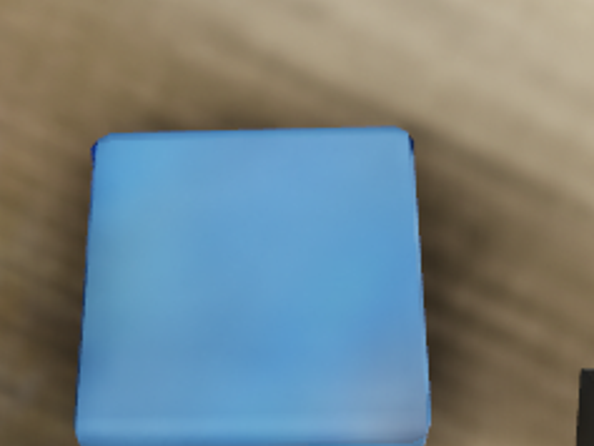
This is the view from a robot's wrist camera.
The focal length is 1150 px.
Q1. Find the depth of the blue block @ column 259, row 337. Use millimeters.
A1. 99 mm

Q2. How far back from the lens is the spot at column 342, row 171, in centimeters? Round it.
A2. 11 cm

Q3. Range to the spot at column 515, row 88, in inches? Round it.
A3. 4 in

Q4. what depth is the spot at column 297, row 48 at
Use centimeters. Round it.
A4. 11 cm

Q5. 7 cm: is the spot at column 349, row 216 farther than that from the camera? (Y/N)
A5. Y

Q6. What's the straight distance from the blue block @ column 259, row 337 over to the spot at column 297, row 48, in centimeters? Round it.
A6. 3 cm

